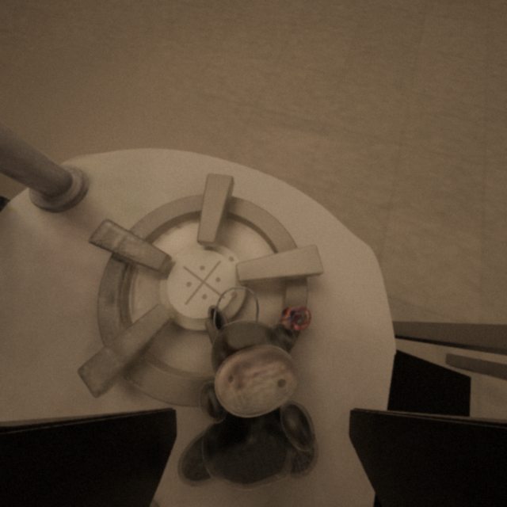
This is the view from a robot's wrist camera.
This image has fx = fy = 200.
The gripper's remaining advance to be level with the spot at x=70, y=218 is 8.4 cm.
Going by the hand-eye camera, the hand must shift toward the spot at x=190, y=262 up.
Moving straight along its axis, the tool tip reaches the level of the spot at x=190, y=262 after 5.4 cm.
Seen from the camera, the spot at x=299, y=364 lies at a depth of 11.8 cm.
